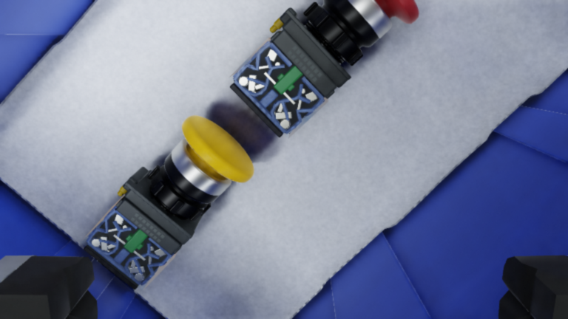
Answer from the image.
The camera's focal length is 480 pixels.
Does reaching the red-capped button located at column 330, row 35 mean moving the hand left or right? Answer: right
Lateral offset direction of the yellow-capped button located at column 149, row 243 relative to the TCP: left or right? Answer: left
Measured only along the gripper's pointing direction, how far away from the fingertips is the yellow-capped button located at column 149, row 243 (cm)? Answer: 11.4
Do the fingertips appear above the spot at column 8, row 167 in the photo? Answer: No.
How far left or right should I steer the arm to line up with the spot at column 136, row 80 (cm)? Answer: 7.3 to the left
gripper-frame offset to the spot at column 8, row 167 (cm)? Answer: 13.9 to the left, then 1.4 down, then 14.5 forward
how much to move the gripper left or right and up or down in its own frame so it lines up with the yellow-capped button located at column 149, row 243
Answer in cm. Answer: 6.3 to the left, then 4.1 down
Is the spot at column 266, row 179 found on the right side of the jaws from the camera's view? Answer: No.
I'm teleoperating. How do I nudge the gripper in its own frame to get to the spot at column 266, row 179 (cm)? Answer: 1.1 to the left, then 2.1 down, then 14.5 forward
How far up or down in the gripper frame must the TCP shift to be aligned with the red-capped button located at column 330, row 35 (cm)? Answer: 4.9 up
